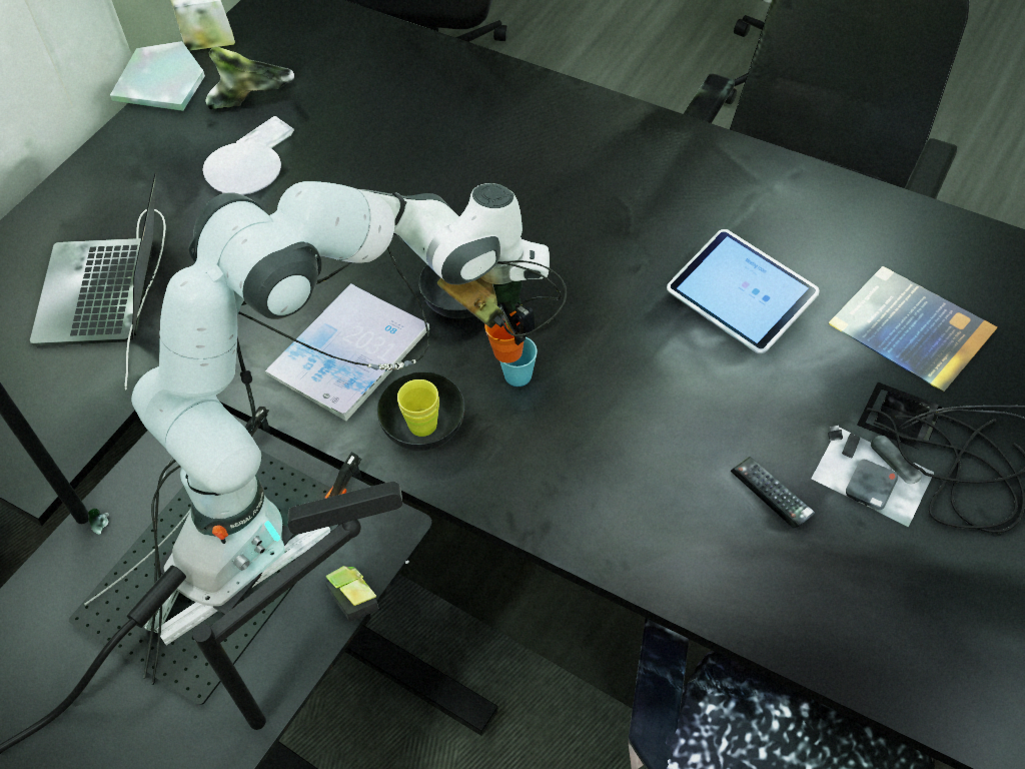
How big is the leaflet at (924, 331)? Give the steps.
Real span ≈ 26.7 cm
Opposite edges: (857, 292), (970, 359)
Span in pixels = sqrt((970 - 857)^2 + (359 - 292)^2) = 131 px
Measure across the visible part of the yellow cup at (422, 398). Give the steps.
Real span ≈ 7.8 cm
Opposite edges: (397, 398), (438, 398)
Span in pixels = 438 - 397 = 41 px
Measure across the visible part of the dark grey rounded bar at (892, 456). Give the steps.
Real span ≈ 11.6 cm
Opposite edges: (874, 437), (917, 482)
Span in pixels = sqrt((917 - 874)^2 + (482 - 437)^2) = 62 px
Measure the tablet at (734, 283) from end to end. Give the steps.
Real span ≈ 25.8 cm
Opposite edges: (694, 256), (791, 323)
Span in pixels = sqrt((791 - 694)^2 + (323 - 256)^2) = 118 px
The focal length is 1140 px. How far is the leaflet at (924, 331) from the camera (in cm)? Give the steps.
Distance from the camera = focal length * real span / span in pixels = 1140 * 26.7 / 131 = 232.4 cm
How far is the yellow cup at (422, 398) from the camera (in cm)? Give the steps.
Distance from the camera = focal length * real span / span in pixels = 1140 * 7.8 / 41 = 216.9 cm
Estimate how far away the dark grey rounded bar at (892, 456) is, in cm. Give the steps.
Distance from the camera = focal length * real span / span in pixels = 1140 * 11.6 / 62 = 213.3 cm
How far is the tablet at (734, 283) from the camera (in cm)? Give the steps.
Distance from the camera = focal length * real span / span in pixels = 1140 * 25.8 / 118 = 249.3 cm
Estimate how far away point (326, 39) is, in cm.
297.3
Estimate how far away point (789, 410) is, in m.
2.26
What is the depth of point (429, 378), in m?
2.27
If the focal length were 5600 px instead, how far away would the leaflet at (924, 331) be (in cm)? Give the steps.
Distance from the camera = focal length * real span / span in pixels = 5600 * 26.7 / 131 = 1141.4 cm
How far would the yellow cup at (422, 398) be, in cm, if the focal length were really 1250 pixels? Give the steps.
Distance from the camera = focal length * real span / span in pixels = 1250 * 7.8 / 41 = 237.8 cm
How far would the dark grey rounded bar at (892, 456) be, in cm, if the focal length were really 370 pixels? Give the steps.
Distance from the camera = focal length * real span / span in pixels = 370 * 11.6 / 62 = 69.2 cm
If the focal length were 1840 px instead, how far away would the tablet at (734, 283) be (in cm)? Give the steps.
Distance from the camera = focal length * real span / span in pixels = 1840 * 25.8 / 118 = 402.3 cm
